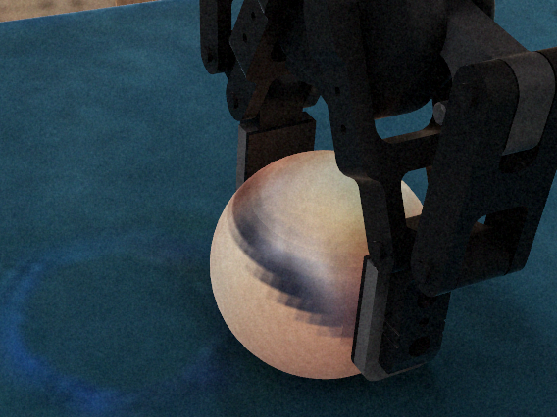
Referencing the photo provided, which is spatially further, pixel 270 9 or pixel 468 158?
pixel 270 9

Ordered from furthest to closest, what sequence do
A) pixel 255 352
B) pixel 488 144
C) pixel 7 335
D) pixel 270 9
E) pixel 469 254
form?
pixel 7 335
pixel 255 352
pixel 270 9
pixel 469 254
pixel 488 144

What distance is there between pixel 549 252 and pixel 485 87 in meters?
0.18

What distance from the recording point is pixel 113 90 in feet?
1.58

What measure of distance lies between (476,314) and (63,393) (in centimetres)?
13.0

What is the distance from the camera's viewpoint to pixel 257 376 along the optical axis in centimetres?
34.1

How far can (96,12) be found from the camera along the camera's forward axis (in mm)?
543

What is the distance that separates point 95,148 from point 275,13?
16.3cm

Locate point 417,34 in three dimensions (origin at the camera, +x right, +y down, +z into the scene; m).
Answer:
(0.029, -0.037, 0.252)

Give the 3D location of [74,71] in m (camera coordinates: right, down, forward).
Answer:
(-0.085, -0.057, 0.493)

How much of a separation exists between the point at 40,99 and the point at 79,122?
0.03 metres

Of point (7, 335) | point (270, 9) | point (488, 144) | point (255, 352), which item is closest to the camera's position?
point (488, 144)

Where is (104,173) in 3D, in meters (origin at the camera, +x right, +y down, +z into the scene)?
(-0.063, -0.013, 0.428)

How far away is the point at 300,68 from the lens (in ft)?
0.99

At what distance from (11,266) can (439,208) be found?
17.3 centimetres

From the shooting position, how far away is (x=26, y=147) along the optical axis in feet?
1.45

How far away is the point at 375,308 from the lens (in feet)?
0.97

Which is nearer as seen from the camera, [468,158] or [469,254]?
[468,158]

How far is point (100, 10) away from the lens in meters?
0.55

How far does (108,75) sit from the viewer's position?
492 millimetres

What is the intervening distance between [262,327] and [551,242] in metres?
0.14

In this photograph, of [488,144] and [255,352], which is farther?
[255,352]

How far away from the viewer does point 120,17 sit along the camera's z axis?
1.772ft
